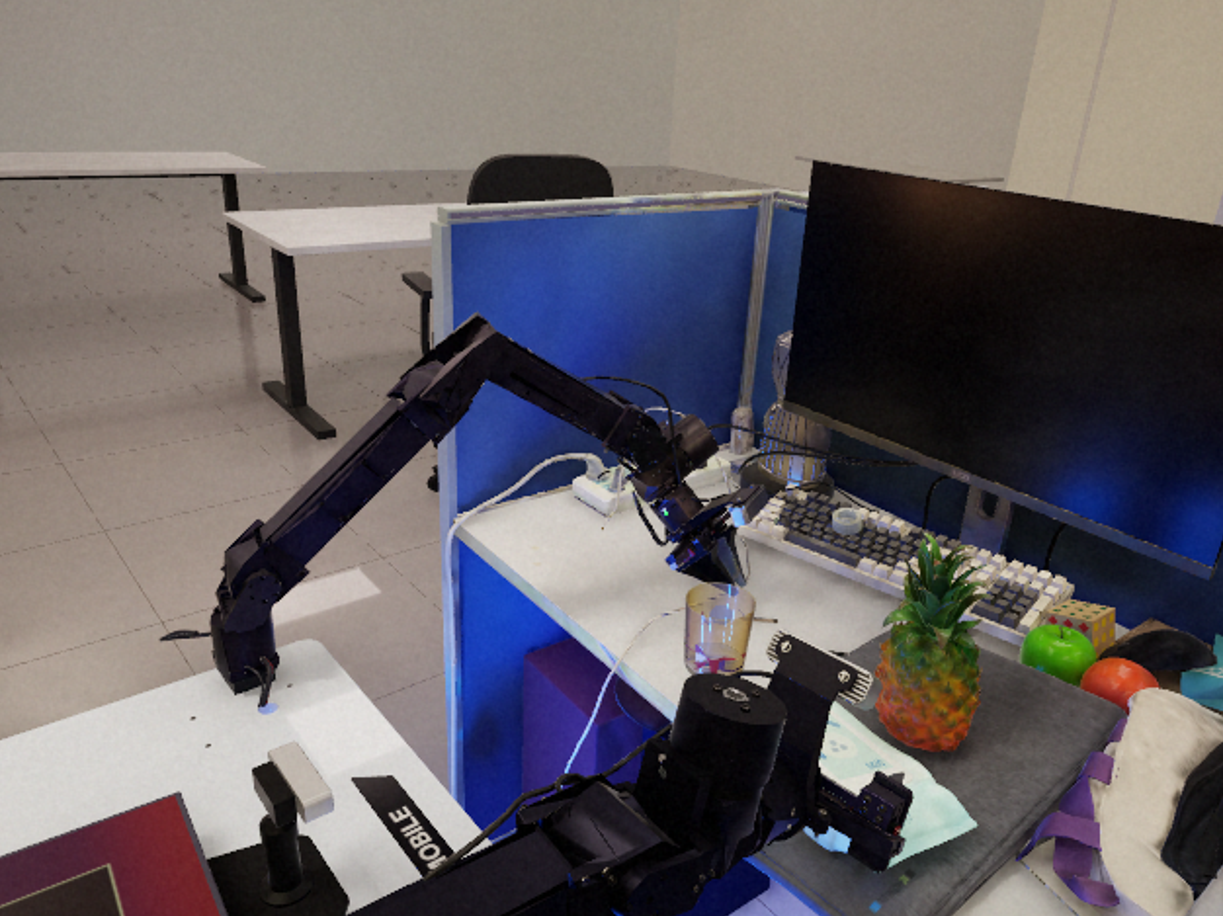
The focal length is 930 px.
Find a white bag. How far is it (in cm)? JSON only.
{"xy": [1091, 834], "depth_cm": 81.9}
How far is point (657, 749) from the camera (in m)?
0.525
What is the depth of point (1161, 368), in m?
0.994
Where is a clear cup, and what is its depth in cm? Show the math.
Location: (706, 633)
Edge pixels: (683, 628), (752, 628)
Size in the image = 752 - 683 = 69 px
Real size ~ 7.7 cm
Depth = focal length * real size / size in the image = 930 * 7.7 / 69 = 103.8 cm
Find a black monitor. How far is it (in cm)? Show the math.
Location: (1085, 385)
Edge pixels: (1023, 505), (1071, 201)
Size in the image = sqrt((1071 - 1023)**2 + (505 - 201)**2) = 308 px
Real size ~ 36.2 cm
Depth = focal length * real size / size in the image = 930 * 36.2 / 308 = 109.3 cm
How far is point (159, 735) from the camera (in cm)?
92.1
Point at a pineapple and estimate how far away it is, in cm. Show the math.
Location: (928, 698)
Edge pixels: (922, 749), (940, 552)
Size in the image = sqrt((940 - 922)**2 + (749 - 552)**2) = 198 px
Real size ~ 20.3 cm
Depth = focal length * real size / size in the image = 930 * 20.3 / 198 = 95.3 cm
